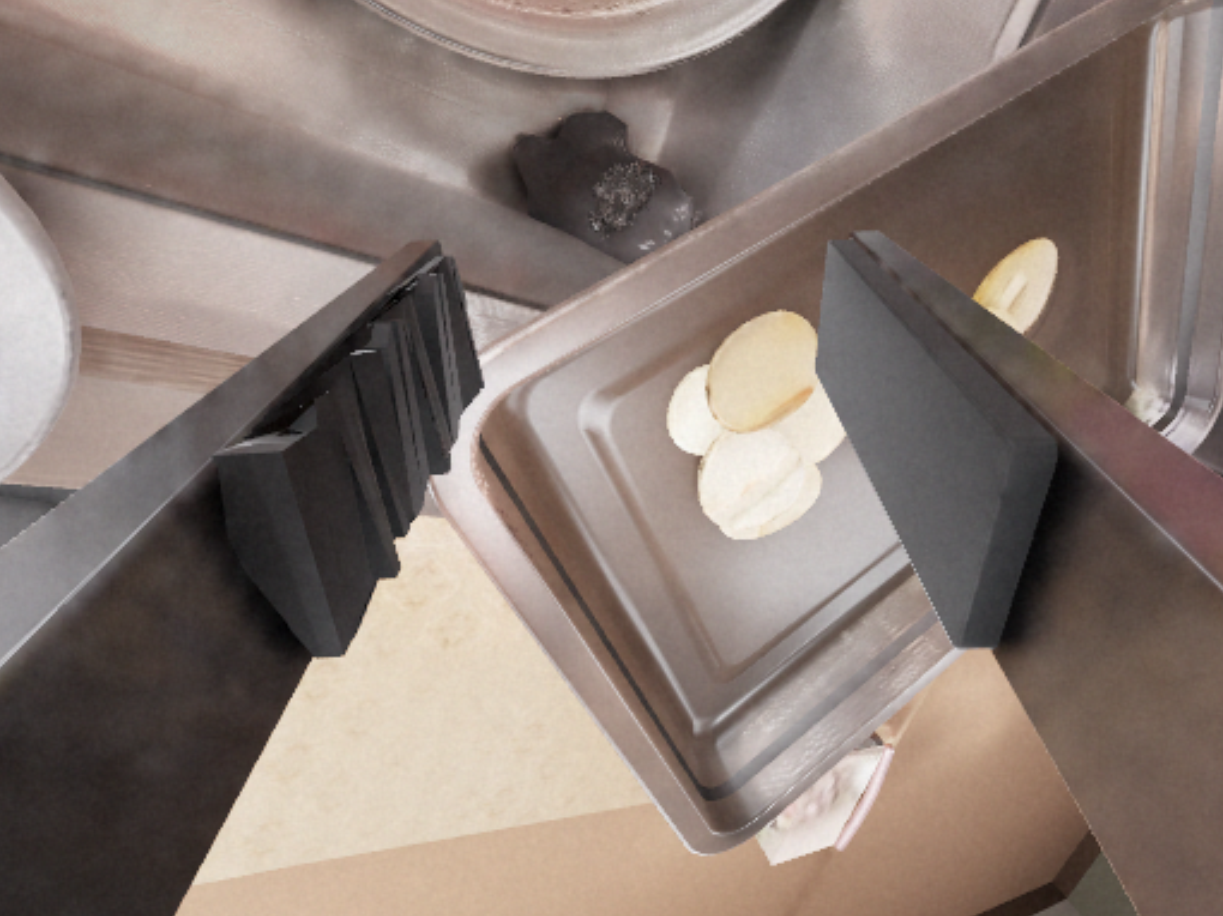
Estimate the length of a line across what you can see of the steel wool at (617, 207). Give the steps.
Physical span ≈ 4.8 cm
Edge pixels: (604, 237), (637, 163)
Apparent span = √((637 − 604)² + (237 − 163)²) = 81 px
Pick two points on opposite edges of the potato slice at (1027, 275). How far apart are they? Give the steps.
Physical span ≈ 3.4 cm
Edge pixels: (1004, 308), (1051, 242)
Apparent span = √((1051 − 1004)² + (308 − 242)²) = 81 px
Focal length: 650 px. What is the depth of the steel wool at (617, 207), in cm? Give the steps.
Distance = focal length × physical span ÷ apparent span = 650 × 4.8 ÷ 81 = 38.5 cm
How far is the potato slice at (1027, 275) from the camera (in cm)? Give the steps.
Distance = focal length × physical span ÷ apparent span = 650 × 3.4 ÷ 81 = 27.3 cm
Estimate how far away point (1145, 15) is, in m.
0.21
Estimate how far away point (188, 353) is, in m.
0.16
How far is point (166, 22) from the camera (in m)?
0.32
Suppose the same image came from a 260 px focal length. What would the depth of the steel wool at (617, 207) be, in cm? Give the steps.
Distance = focal length × physical span ÷ apparent span = 260 × 4.8 ÷ 81 = 15.4 cm
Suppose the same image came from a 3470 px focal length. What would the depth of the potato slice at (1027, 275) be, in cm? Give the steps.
Distance = focal length × physical span ÷ apparent span = 3470 × 3.4 ÷ 81 = 145.7 cm
